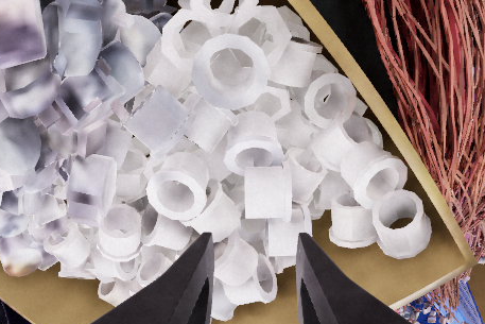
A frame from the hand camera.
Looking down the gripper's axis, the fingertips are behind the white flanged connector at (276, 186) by 2.3 cm.
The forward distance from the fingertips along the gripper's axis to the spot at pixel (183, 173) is 2.1 cm.
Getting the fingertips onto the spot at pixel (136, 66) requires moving 4.5 cm left, 5.1 cm up and 3.9 cm forward.
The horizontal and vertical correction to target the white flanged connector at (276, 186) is 0.8 cm right and 0.9 cm up.
